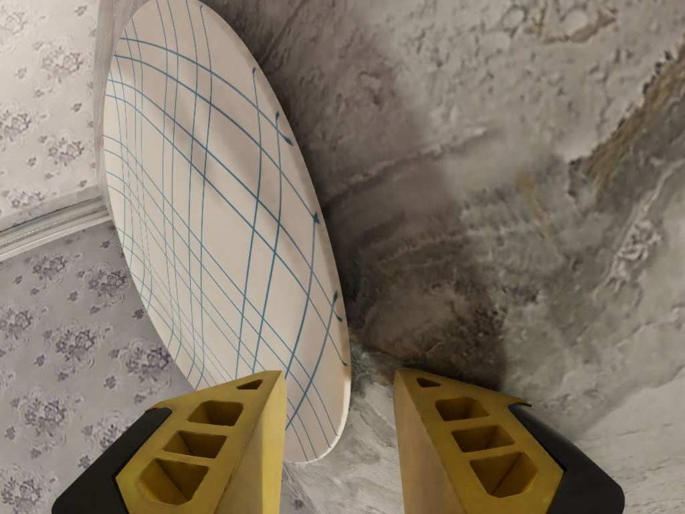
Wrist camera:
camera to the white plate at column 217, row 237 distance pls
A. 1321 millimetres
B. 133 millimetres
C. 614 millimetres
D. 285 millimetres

B

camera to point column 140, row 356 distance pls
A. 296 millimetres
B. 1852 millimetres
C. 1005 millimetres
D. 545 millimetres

A

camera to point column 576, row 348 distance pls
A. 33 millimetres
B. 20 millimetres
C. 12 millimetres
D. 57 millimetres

D

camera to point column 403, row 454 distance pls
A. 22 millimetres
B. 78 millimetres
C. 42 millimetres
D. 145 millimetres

B

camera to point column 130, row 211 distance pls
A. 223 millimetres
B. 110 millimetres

A

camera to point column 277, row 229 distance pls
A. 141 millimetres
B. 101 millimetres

B

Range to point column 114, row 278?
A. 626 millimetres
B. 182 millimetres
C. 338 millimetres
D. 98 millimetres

C

